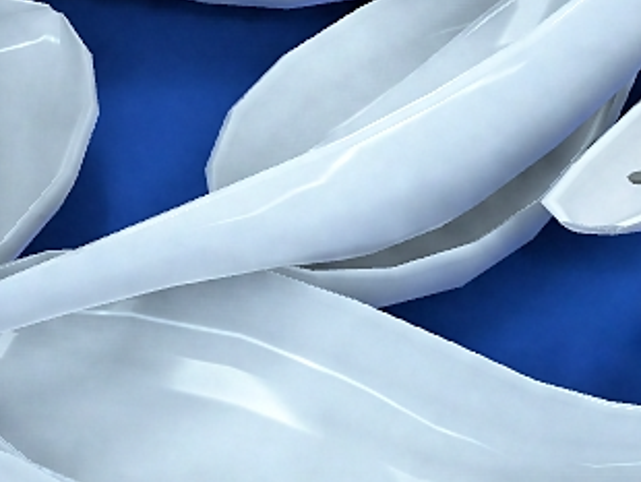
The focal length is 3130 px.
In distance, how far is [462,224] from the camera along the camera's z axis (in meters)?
0.385

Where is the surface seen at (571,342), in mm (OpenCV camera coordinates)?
(30, 12, 375)

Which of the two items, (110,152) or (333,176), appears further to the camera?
(110,152)

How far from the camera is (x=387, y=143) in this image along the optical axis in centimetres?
35.7

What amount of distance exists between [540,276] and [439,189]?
0.090ft

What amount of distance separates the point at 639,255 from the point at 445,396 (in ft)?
0.144

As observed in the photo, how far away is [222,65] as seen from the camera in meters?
0.409

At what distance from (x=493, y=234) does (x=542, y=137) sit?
0.013 meters

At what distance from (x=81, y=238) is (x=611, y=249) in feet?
0.214

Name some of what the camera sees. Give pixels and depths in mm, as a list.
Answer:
- spoon [358, 191]: 356 mm

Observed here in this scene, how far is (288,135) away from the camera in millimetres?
390

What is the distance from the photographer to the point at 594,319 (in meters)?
0.378

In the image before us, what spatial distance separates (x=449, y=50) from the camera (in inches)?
15.83

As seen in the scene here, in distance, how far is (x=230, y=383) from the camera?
363 mm

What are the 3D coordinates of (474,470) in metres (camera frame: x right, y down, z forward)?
(0.017, 0.026, 0.352)

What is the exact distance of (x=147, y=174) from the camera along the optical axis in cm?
39.2
